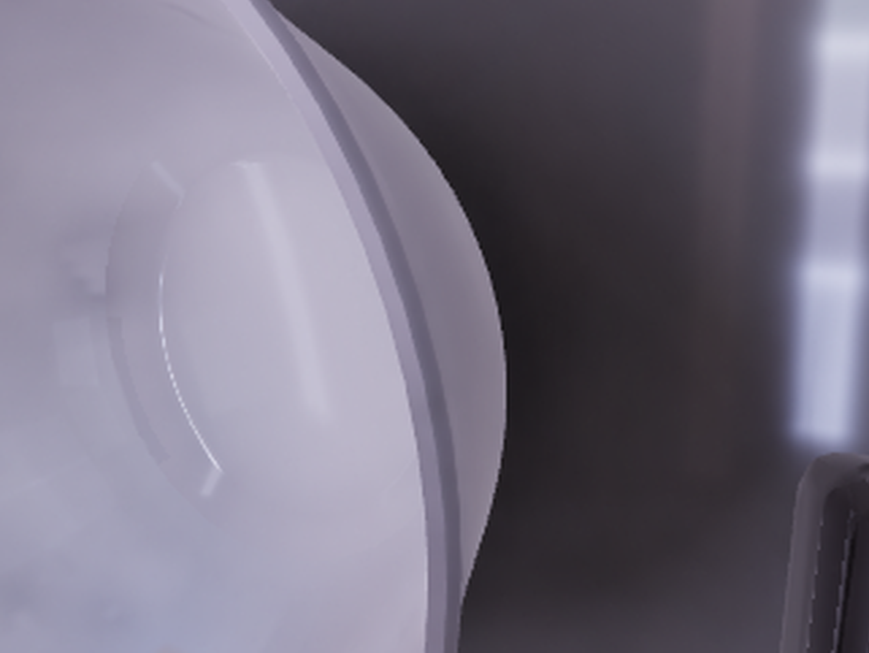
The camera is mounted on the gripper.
To point right at the spot at x=845, y=204, I need to shift 5.3 centimeters to the right and 2.5 centimeters up.
In the wrist view, the vertical jog that puts the tool tip in line with the spot at x=753, y=245 is 2.0 centimeters up.
Measured left/right from the fingertips, the spot at x=753, y=245 sits 4.4 centimeters to the right.
Relative to the jaws, the side-to-side position of the spot at x=180, y=356 is 3.8 centimeters to the left.
